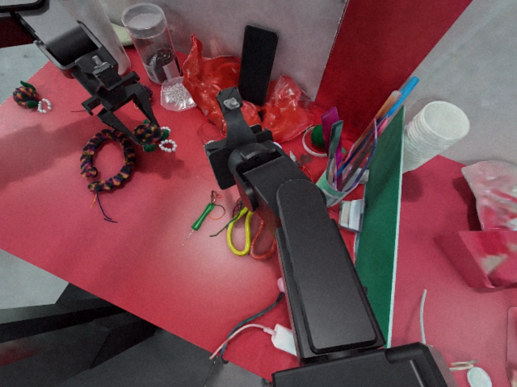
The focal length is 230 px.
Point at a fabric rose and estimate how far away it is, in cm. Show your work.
Location: (149, 129)
Endpoints: (154, 124), (154, 150)
Size in the image = 150 - 124 = 26 px
Real size ≈ 5.0 cm
Distance = focal length × real size / size in the image = 230 × 5.0 / 26 = 44.2 cm
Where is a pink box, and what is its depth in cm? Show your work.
Location: (495, 257)
Endpoints: (474, 231), (474, 287)
Size in the image = 287 - 231 = 56 px
Real size ≈ 11.2 cm
Distance = focal length × real size / size in the image = 230 × 11.2 / 56 = 46.0 cm
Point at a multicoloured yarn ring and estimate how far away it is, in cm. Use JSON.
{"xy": [87, 169], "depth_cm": 49.6}
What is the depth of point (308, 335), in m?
0.150
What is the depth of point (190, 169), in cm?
53.2
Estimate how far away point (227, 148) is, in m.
0.325
